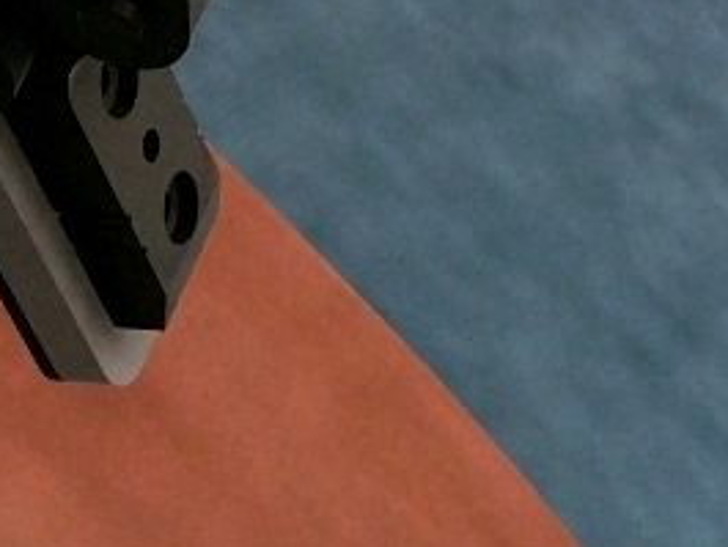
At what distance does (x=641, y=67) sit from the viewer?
493mm

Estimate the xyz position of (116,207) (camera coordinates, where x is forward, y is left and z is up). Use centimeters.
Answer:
(27.3, 2.1, 0.6)

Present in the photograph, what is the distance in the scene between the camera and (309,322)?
365 millimetres

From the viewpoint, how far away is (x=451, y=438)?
1.199ft

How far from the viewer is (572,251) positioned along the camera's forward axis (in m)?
0.45

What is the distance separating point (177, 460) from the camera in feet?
1.10

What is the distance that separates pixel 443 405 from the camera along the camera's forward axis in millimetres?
370

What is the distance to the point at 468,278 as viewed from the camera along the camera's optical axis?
43.5 cm

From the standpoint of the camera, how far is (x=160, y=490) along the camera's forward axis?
330mm

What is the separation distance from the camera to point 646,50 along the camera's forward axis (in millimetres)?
497
